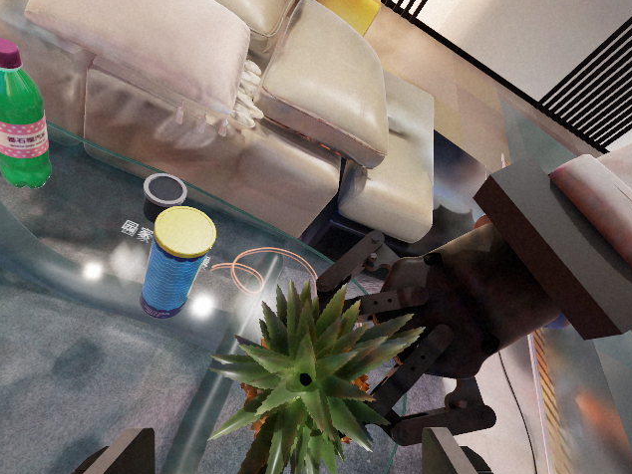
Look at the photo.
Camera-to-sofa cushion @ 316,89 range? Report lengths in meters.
0.901

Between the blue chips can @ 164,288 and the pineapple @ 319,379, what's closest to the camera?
pineapple

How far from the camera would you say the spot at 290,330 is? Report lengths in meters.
0.184

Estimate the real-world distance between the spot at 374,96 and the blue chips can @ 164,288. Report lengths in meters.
0.832

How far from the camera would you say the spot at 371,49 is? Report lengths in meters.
1.230

